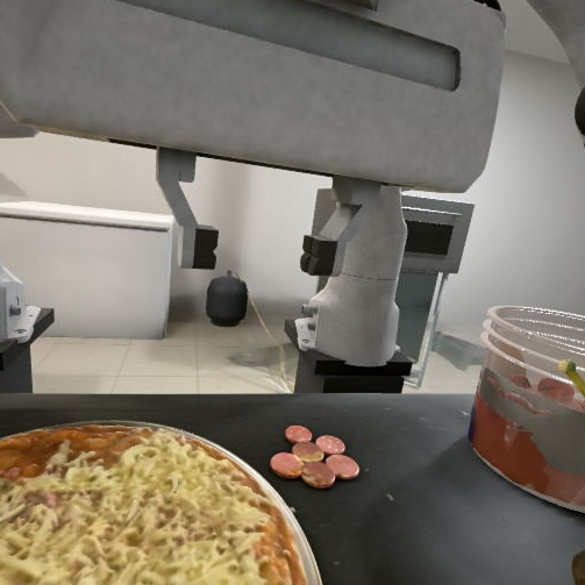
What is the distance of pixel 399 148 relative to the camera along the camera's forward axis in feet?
0.542

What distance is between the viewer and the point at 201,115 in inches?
5.21

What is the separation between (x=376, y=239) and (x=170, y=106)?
480 millimetres

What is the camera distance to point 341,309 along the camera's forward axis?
61.4cm

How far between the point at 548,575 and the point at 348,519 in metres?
0.155

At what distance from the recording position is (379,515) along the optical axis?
33.4 cm

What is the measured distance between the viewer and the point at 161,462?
1.076ft

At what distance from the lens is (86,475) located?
0.999ft

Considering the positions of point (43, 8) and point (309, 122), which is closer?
point (43, 8)

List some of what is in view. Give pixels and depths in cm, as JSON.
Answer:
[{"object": "sausage slice", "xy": [280, 464], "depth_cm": 37.2}, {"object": "clear sausage bucket", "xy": [571, 441], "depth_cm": 36.5}]

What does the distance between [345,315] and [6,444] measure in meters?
0.460

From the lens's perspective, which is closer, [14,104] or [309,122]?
[14,104]

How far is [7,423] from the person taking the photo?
373 mm

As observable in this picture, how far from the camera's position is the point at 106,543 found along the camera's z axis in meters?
0.250

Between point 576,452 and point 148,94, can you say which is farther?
point 576,452

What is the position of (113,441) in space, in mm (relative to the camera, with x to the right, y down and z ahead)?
(-171, 142, 343)

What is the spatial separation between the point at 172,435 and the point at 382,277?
15.09 inches

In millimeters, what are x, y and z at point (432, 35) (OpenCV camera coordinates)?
(55, -102, 157)
